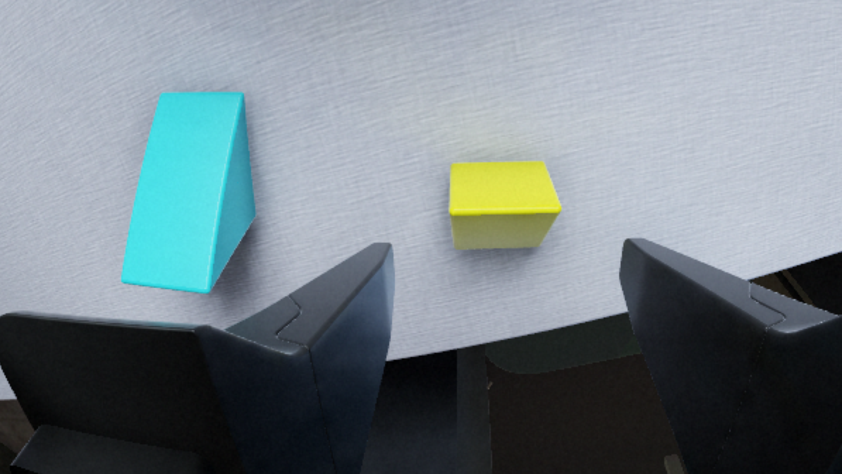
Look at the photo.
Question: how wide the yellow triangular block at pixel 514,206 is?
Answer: ~2.7 centimetres

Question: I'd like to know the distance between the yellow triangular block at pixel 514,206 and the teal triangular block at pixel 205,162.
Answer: ~8.3 centimetres

